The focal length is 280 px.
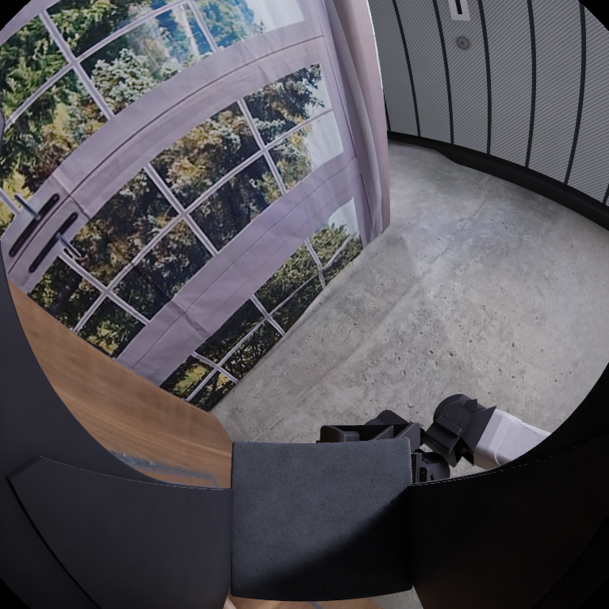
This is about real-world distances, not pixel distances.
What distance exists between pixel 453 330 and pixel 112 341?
2.724ft

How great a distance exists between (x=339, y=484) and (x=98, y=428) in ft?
1.25

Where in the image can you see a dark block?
(316, 533)

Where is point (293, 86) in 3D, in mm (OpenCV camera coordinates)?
(-21, -417, 428)

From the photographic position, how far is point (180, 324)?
1.849 feet

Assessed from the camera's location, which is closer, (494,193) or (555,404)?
(555,404)

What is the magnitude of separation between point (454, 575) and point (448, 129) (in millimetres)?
1542

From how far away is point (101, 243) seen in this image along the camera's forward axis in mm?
369

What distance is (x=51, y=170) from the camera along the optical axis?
0.26 meters

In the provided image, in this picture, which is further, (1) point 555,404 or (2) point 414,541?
(1) point 555,404

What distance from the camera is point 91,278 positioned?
0.38 m

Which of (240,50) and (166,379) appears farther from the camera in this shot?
(166,379)

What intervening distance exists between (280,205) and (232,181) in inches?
5.12

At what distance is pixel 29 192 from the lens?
0.799 ft

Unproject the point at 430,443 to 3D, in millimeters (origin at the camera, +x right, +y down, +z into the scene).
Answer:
(144, 159, 272)

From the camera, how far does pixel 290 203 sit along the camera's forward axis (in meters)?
0.59

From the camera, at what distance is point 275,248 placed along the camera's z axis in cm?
63.4

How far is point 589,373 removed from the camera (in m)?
0.47
